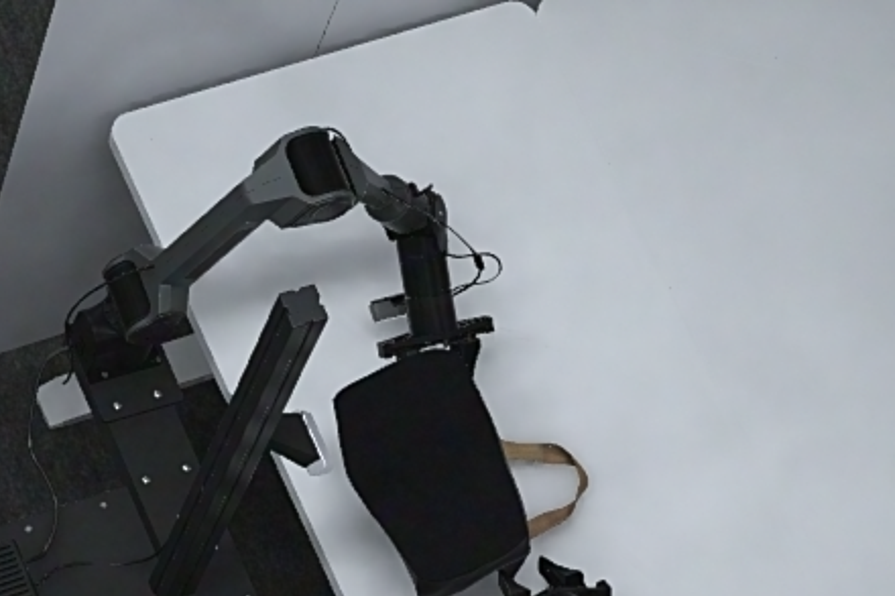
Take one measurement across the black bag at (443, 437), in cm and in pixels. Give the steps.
Real size: about 28.1 cm
Opposite edges: (398, 360), (520, 566)
Size in pixels = sqrt((520 - 398)^2 + (566 - 360)^2) = 239 px
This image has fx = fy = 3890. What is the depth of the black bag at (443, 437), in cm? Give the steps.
Depth = focal length * real size / size in pixels = 3890 * 28.1 / 239 = 457.4 cm
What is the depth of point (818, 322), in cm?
493.2
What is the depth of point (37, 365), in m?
5.443
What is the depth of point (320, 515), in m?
4.648
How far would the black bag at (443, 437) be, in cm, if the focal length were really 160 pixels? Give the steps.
Depth = focal length * real size / size in pixels = 160 * 28.1 / 239 = 18.8 cm
